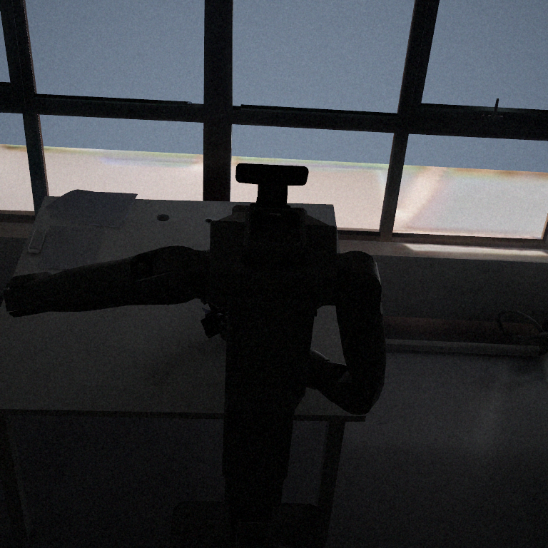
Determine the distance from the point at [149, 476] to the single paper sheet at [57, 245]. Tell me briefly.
About 3.1 ft, straight-line.
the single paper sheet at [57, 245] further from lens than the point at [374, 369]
Yes
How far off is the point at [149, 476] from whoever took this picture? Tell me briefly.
It's roughly 10.1 ft from the lens.
